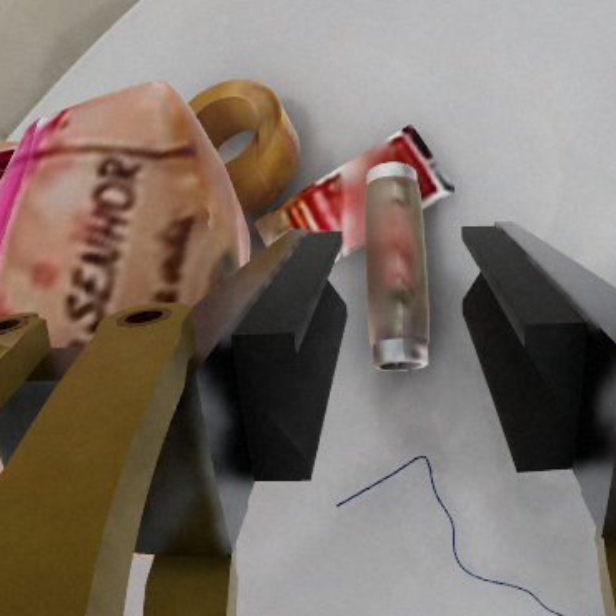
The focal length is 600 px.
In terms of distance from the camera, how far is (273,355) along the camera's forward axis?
0.07m

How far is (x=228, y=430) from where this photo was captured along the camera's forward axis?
0.07 metres

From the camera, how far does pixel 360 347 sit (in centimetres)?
17.4

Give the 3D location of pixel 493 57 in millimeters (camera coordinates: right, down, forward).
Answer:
(64, -91, 195)

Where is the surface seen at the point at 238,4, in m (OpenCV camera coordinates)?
(-0.035, -0.136, 0.245)

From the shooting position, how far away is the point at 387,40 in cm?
21.1

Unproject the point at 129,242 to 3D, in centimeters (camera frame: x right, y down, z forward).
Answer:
(-3.7, -1.4, 11.9)

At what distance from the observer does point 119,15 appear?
0.33m

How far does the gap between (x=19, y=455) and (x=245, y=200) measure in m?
0.17

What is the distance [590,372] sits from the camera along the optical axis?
0.204 feet

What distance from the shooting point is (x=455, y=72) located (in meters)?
0.20

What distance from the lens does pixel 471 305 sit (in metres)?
0.12

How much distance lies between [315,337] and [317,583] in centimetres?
8.7

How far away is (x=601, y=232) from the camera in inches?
6.38
